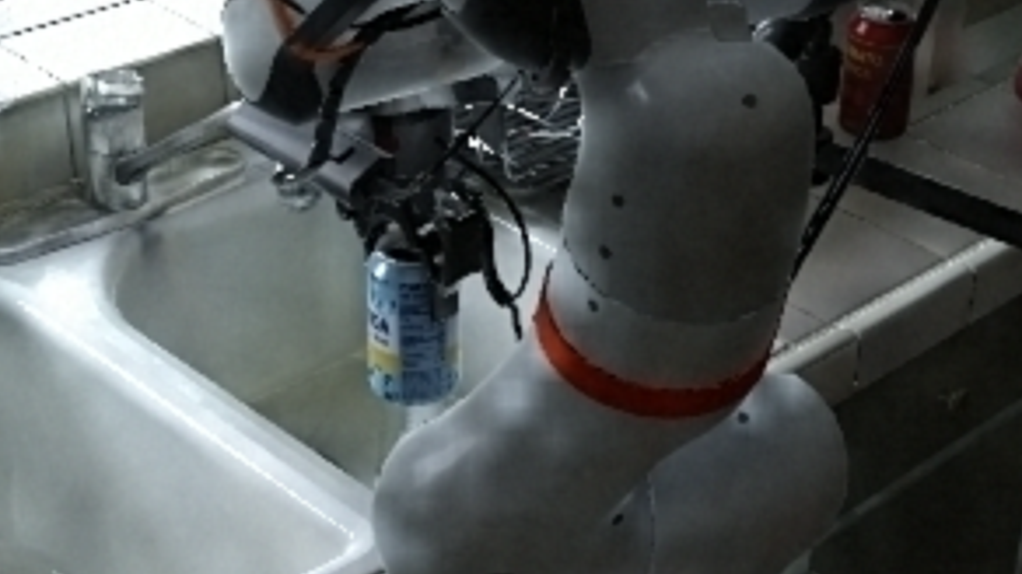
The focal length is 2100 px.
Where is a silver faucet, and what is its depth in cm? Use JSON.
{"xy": [68, 215], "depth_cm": 168.3}
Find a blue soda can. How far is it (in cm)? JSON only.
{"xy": [404, 330], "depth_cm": 149.2}
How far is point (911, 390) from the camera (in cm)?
176.4
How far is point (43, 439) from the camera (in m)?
1.639
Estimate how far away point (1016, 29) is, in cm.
208.4
